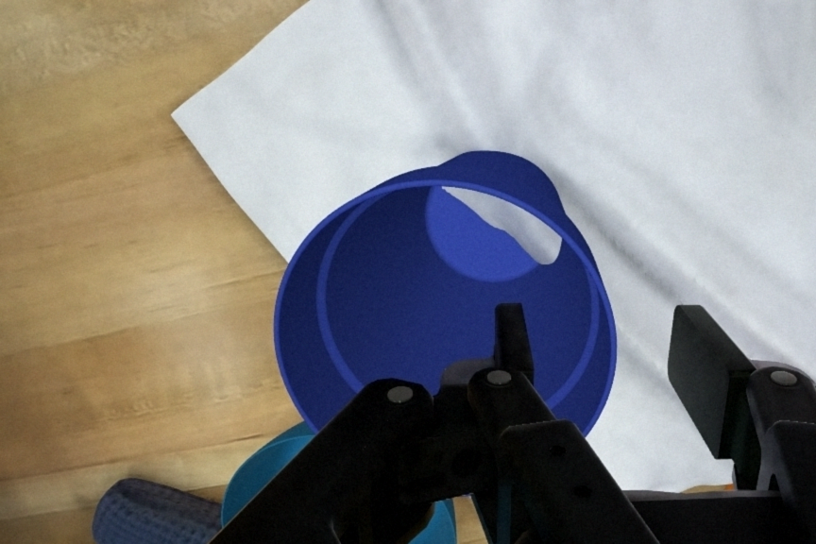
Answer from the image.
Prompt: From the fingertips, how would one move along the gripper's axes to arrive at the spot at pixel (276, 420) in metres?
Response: left: 0.143m, then down: 0.128m, then forward: 0.156m

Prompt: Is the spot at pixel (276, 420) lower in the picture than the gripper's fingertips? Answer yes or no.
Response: yes

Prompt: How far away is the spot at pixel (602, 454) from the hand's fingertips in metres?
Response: 0.192m

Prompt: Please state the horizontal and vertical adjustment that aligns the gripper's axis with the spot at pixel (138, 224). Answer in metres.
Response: left: 0.204m, then down: 0.017m

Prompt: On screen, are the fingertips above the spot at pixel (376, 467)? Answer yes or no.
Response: yes

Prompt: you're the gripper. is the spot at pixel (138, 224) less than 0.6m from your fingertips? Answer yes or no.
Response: yes

